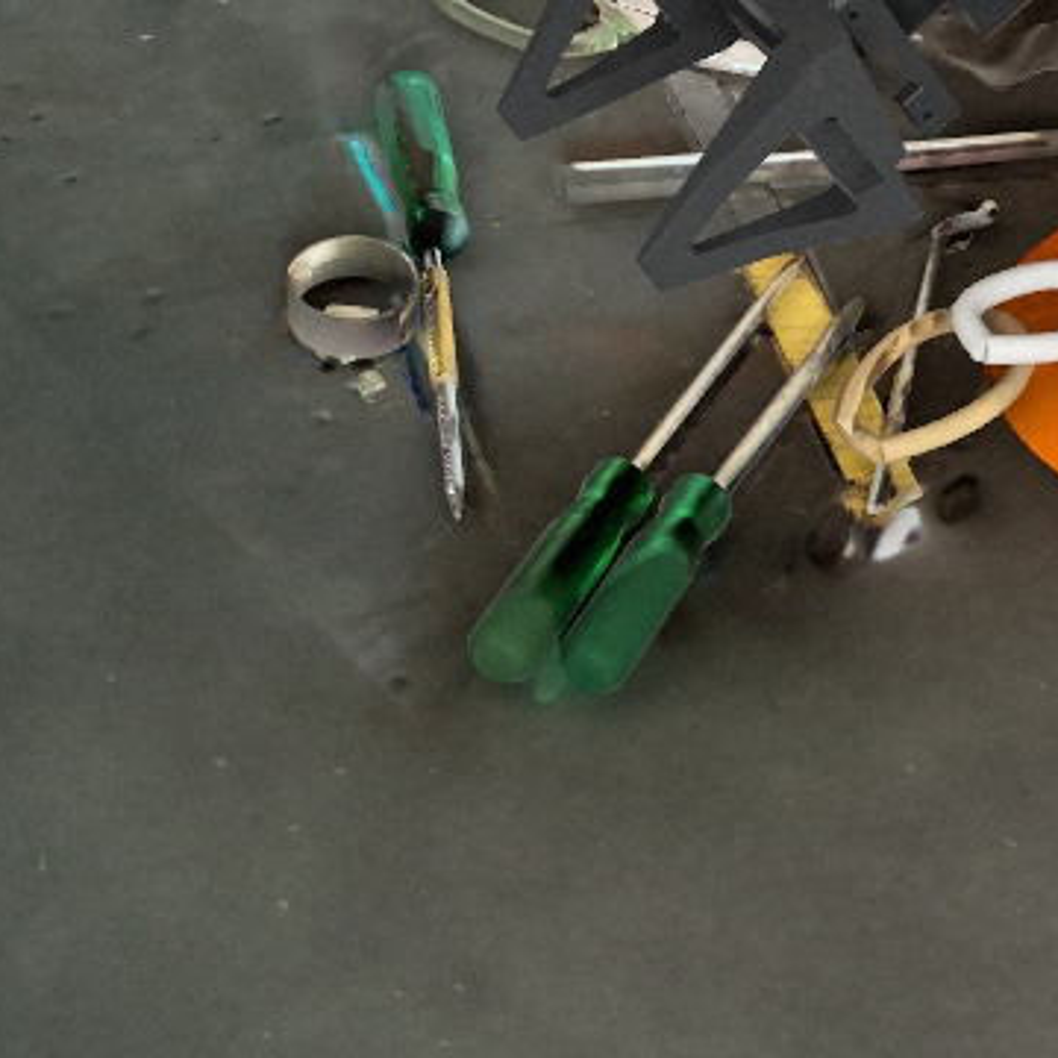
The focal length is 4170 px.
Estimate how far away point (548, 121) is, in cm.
127.7
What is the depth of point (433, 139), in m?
1.53
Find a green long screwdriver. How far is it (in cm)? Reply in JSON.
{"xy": [524, 633], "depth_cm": 134.2}
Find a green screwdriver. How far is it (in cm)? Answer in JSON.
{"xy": [409, 113], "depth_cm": 153.9}
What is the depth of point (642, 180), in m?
1.53
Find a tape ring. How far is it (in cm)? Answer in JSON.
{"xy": [330, 333], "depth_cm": 146.3}
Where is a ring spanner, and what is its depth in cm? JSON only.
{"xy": [991, 207], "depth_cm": 154.1}
